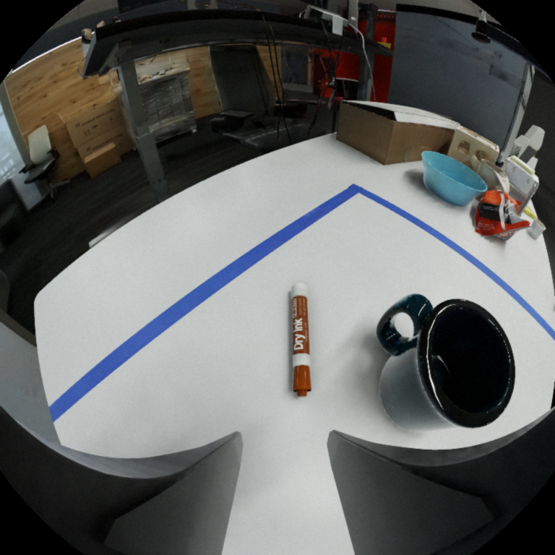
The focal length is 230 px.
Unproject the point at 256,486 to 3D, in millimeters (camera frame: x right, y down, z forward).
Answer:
(-18, 181, 144)

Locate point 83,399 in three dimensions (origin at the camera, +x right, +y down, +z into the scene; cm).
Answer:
(-22.7, 14.3, 17.8)

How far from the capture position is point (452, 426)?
108 mm

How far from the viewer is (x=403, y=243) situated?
31.9cm

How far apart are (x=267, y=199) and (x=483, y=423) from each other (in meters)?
0.409

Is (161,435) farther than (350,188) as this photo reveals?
No

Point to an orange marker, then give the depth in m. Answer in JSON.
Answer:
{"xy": [303, 334], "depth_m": 0.218}

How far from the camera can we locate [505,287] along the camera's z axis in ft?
0.854

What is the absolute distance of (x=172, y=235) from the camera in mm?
339

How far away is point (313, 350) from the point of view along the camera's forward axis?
0.740 feet

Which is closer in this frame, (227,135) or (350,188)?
(350,188)

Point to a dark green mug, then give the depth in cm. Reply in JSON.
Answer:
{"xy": [452, 354], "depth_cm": 18.3}

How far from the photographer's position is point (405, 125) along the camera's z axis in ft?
1.367

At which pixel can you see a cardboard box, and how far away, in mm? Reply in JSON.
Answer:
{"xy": [410, 126], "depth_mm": 427}

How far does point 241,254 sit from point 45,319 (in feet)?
1.152

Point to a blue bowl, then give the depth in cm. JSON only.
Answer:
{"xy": [465, 187], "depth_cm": 33.4}

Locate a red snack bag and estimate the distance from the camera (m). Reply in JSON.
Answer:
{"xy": [492, 204], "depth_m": 0.324}

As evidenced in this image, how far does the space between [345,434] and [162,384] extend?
19.8 centimetres

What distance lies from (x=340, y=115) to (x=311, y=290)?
0.560 metres

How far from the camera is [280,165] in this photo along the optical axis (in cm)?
47.5

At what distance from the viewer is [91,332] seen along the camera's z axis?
23.4 centimetres
